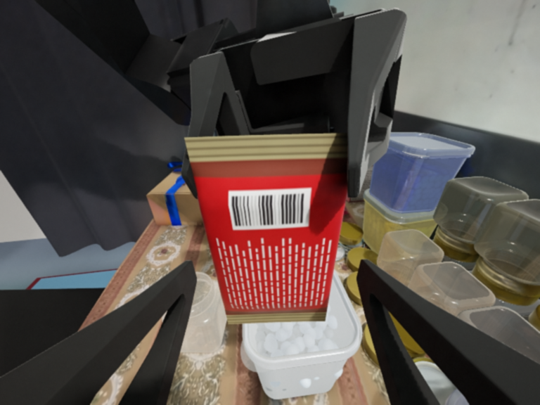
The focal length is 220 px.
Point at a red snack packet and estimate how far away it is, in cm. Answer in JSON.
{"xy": [278, 221], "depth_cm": 9.3}
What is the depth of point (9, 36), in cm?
63.9
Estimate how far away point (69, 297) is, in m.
0.490
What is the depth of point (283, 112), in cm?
15.7
